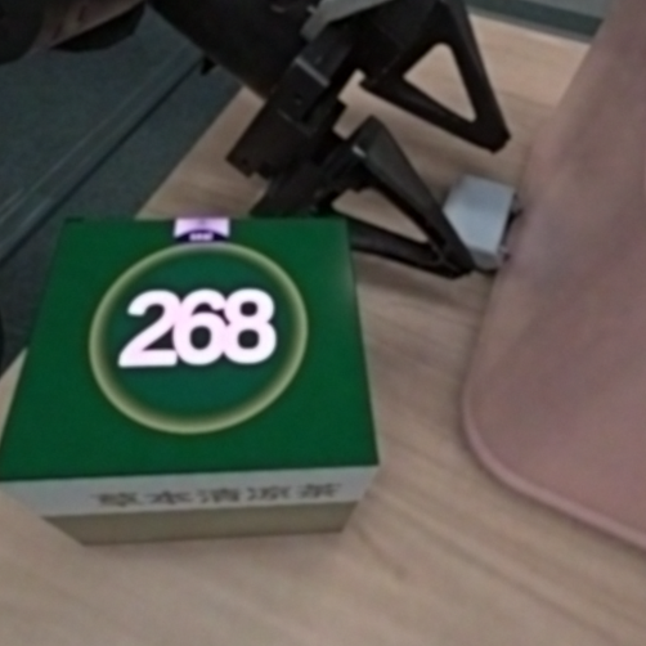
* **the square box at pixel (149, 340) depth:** 13.5 cm
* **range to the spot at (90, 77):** 119.4 cm
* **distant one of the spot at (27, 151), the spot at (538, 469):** The spot at (27, 151)
